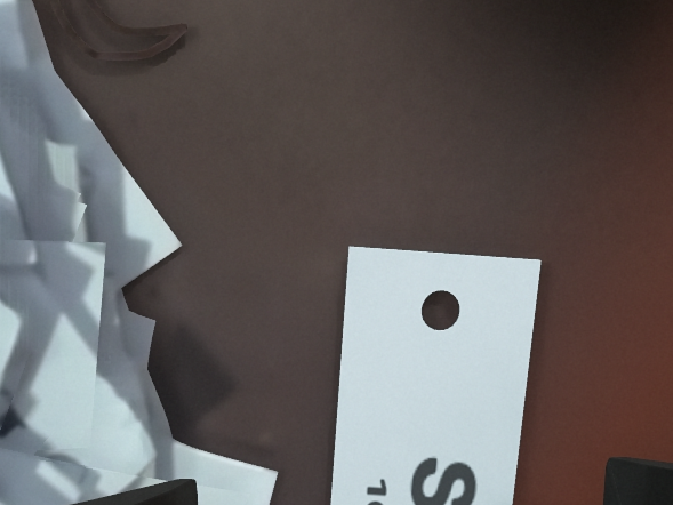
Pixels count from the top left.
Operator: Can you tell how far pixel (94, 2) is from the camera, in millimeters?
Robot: 165 mm
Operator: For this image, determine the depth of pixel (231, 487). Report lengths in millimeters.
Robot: 185 mm
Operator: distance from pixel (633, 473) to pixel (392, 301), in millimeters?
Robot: 67 mm
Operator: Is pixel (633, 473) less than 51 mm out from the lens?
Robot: nope
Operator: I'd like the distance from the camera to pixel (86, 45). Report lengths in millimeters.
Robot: 166 mm
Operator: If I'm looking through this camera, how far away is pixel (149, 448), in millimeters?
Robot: 176 mm
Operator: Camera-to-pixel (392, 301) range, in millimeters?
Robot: 175 mm
